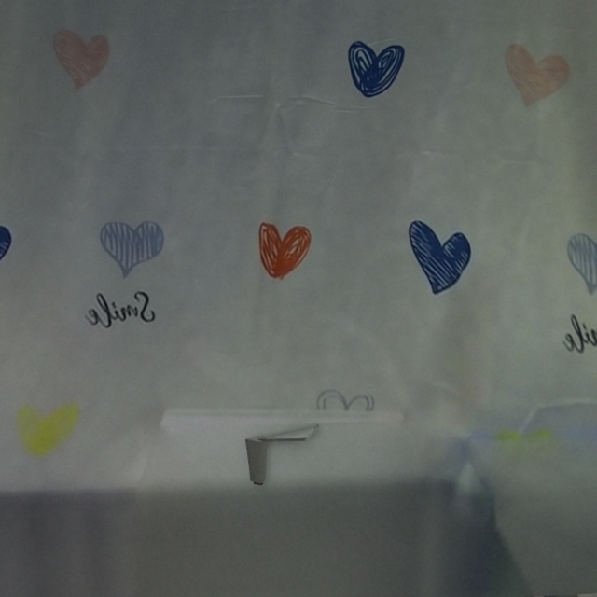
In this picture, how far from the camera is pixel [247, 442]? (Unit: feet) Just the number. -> 5.2
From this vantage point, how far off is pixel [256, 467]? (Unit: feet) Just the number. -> 5.2
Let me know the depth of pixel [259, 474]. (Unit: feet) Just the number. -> 5.2
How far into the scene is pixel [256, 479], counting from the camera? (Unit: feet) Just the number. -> 5.2
